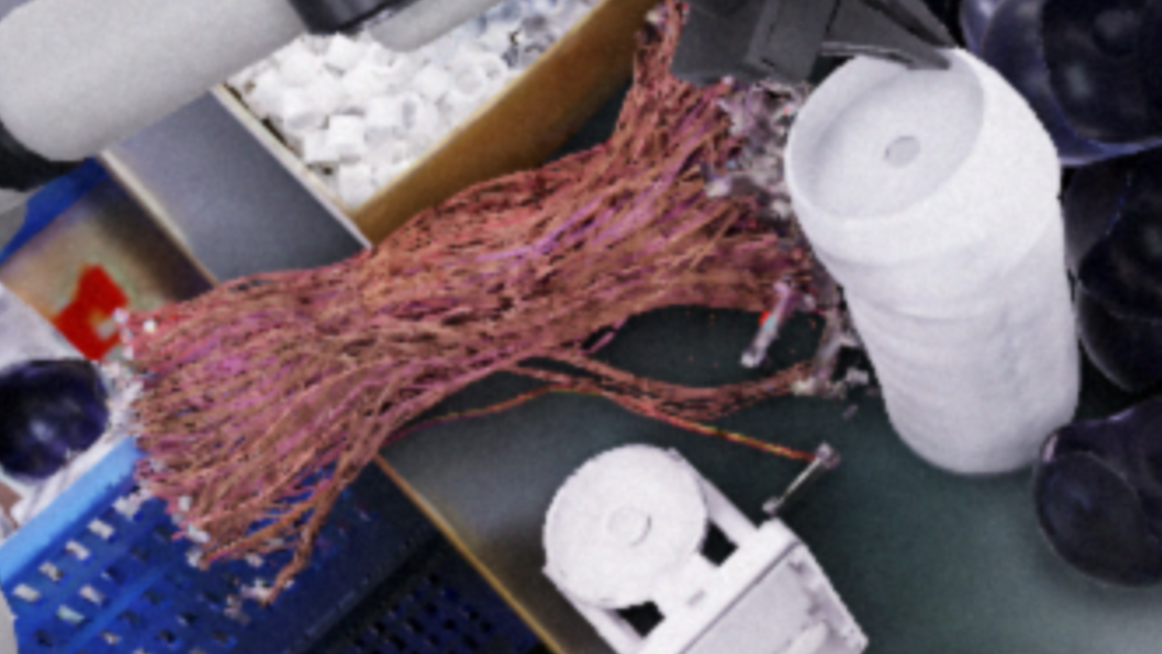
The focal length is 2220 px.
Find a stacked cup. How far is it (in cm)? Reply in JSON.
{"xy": [957, 183], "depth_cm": 87.7}
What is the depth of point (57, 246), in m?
1.83
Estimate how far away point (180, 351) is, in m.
1.29
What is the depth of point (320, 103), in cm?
127.1
